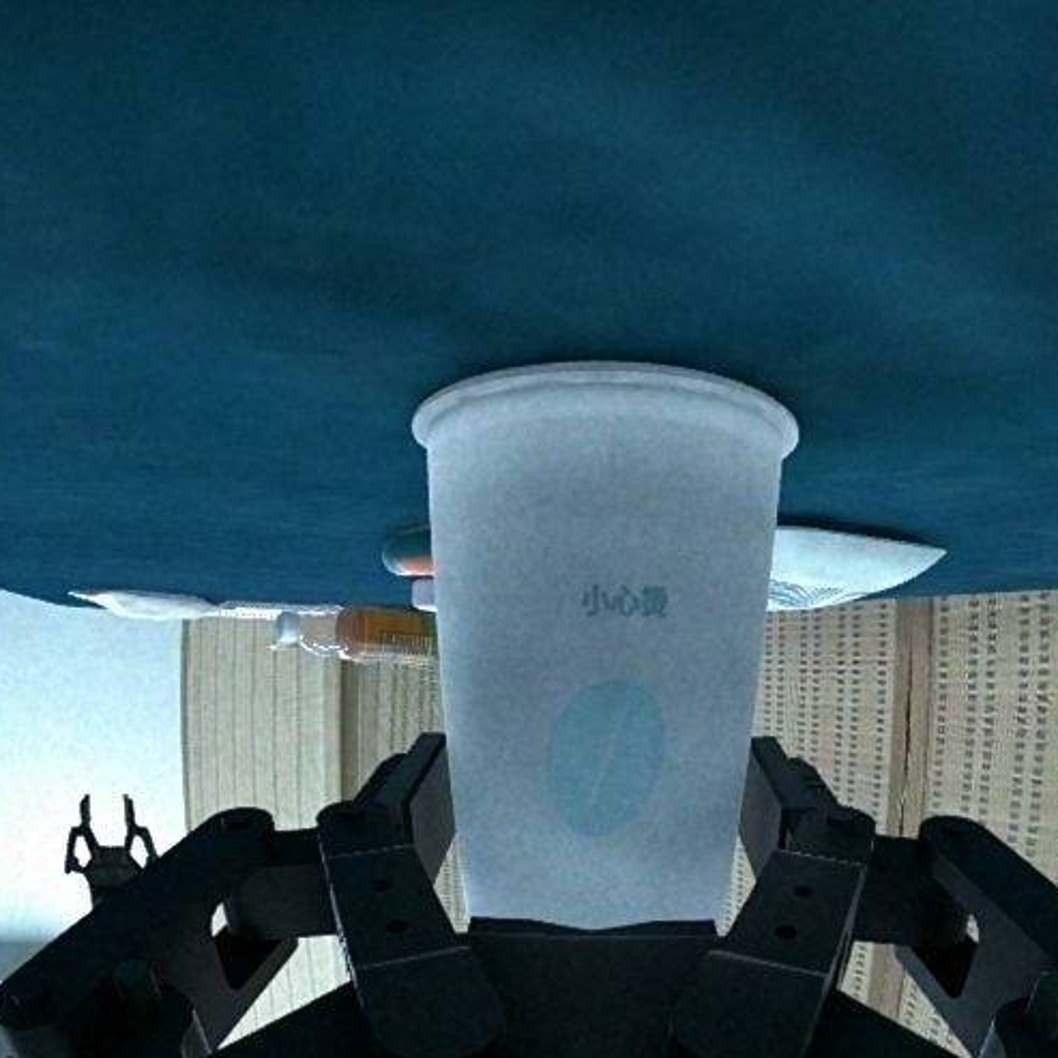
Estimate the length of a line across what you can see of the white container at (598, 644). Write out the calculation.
Real size ~ 5.7 cm
Edge pixels: (437, 637), (761, 652)
Size in the image = sqrt((761 - 437)**2 + (652 - 637)**2) = 324 px
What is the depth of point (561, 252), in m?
0.07
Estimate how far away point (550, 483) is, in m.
0.11
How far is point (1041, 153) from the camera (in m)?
0.05
